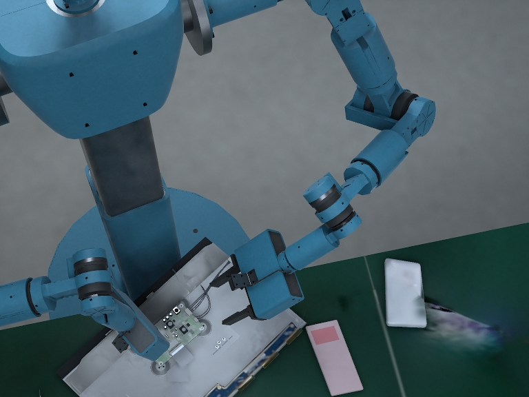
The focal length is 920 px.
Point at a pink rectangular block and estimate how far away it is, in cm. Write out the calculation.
Location: (336, 372)
Edges: (320, 323), (347, 392)
Size in the image = √((347 − 320)² + (392 − 323)²) = 74 px
True size ≈ 14.9 cm
Depth = focal length × true size ÷ size in the image = 920 × 14.9 ÷ 74 = 185.2 cm
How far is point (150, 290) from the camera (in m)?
1.88
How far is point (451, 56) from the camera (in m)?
3.06
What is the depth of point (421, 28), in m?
3.12
